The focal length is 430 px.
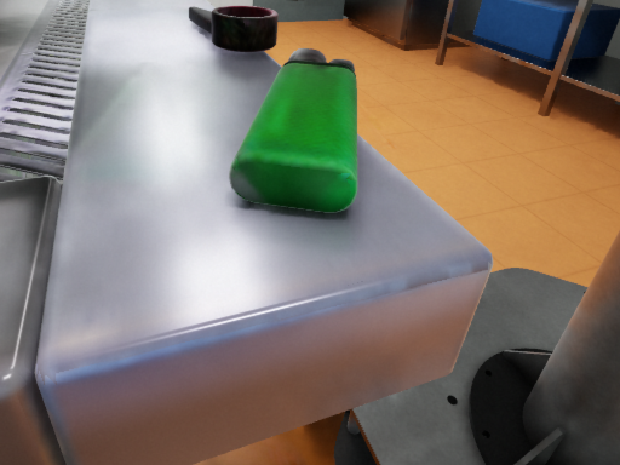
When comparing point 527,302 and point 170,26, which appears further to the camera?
point 527,302

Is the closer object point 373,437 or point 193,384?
point 193,384

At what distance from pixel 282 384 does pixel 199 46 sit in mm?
144

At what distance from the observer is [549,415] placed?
552 millimetres

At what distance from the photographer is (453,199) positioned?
1.543 m

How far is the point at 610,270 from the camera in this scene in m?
0.446

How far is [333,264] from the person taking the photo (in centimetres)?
7.5

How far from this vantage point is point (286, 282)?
0.070m

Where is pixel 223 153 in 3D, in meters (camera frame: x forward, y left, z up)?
(0.100, 0.022, 0.020)

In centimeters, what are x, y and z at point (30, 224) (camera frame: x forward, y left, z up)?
(7.4, 5.1, 0.2)

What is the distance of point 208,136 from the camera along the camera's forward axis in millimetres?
105

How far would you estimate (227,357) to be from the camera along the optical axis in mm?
67

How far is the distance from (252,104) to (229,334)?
80 millimetres

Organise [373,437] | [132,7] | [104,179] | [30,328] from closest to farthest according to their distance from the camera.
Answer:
[30,328] < [104,179] < [132,7] < [373,437]

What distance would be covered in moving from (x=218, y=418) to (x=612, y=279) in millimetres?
467

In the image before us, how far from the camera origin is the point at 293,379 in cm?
7.7

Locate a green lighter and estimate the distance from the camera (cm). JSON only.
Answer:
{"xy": [288, 132], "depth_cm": 8.6}

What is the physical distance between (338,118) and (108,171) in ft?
0.172
